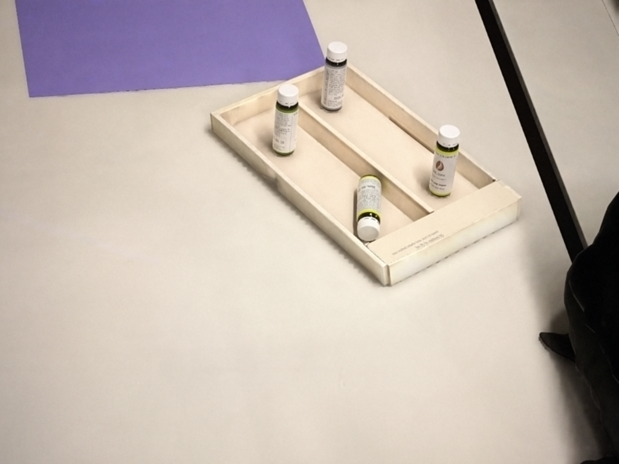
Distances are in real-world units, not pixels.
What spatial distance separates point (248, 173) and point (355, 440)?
37.4cm

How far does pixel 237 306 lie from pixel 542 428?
30.6cm

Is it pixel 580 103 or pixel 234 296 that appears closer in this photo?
pixel 234 296

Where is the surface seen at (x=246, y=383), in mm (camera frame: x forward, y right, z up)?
(1506, -56, -135)

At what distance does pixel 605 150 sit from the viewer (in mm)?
1803

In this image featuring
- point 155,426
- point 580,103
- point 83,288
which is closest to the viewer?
point 155,426

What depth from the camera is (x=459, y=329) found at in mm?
1577

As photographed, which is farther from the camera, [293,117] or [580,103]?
[580,103]

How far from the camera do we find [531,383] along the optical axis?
60.22 inches

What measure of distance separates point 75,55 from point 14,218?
10.97 inches

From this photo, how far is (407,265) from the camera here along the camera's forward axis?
1614 mm

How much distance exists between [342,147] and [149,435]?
428 millimetres

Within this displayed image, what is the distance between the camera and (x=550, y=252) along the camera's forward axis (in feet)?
5.474

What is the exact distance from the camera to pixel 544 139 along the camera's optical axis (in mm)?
1820

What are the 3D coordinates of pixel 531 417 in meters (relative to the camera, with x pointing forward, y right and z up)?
(1.498, 0.197, -0.165)

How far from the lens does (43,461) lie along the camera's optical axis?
142.1 cm

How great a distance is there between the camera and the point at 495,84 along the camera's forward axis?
1877mm

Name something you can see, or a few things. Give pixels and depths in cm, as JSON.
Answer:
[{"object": "yellow banded bottle", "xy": [442, 164], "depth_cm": 168.7}, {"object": "green banded bottle", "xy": [279, 143], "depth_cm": 173.8}, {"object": "grey banded bottle", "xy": [332, 89], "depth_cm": 179.2}]
